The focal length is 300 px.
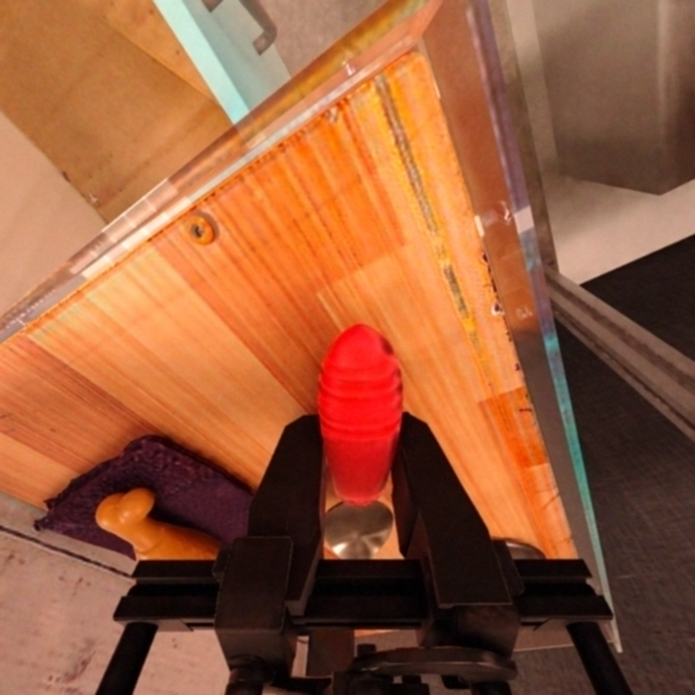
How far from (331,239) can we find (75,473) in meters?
0.170

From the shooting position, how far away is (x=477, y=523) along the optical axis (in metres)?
0.065

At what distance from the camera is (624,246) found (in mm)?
450

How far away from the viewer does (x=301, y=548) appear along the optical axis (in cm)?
6.3

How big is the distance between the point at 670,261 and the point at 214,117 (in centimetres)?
77.7

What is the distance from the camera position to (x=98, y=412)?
121mm

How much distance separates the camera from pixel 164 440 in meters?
0.124

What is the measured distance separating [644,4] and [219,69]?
295 mm

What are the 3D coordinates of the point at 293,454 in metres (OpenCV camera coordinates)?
(-0.015, 0.029, 0.081)

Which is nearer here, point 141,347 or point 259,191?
point 259,191

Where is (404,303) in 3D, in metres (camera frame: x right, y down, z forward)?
(0.018, -0.014, 0.093)

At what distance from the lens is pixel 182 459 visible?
0.123 m

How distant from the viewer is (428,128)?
6.7 cm

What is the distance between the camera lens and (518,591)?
62 millimetres

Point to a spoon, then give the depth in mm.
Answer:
(373, 409), 77 mm

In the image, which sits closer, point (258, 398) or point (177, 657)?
point (258, 398)

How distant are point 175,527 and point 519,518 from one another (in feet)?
0.600

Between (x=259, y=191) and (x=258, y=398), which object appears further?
(x=258, y=398)
